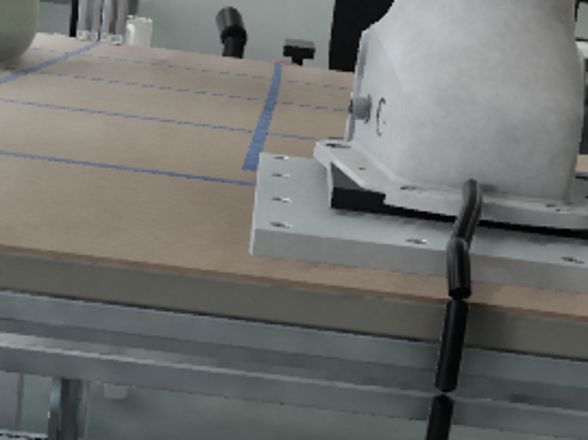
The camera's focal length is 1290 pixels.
1. What's the camera's distance to pixel (451, 155)?
That's 70.4 cm.
2. Tell me which of pixel (18, 408) and pixel (360, 25) sits nearer to the lens.
pixel (18, 408)
3. So how far away from us is pixel (299, 221) in this picture?
Estimated at 66.4 cm.
4. i need the depth for pixel (451, 160)
I'd estimate 70.4 cm.
5. Of pixel (454, 319) and pixel (57, 410), which lies nearer to the camera?
The closer one is pixel (454, 319).
